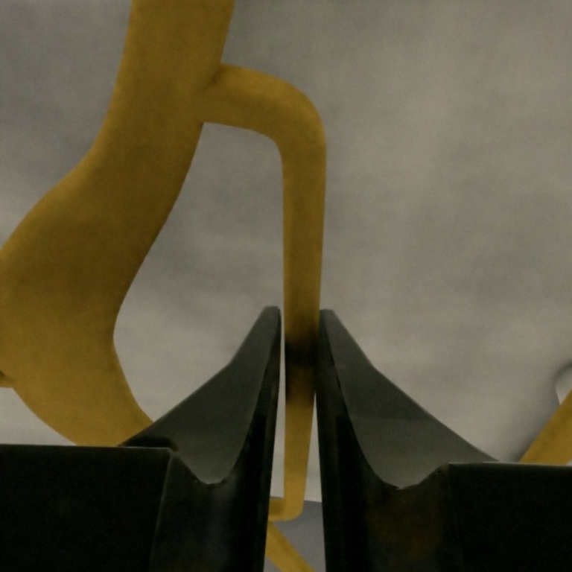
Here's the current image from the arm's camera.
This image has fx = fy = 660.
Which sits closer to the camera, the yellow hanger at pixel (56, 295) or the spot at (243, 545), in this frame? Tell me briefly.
The spot at (243, 545), I think.
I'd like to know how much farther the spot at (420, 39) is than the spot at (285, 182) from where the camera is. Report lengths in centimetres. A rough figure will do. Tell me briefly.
5 cm, approximately.
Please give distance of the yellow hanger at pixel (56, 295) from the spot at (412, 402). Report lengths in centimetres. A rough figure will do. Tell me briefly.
roughly 7 cm
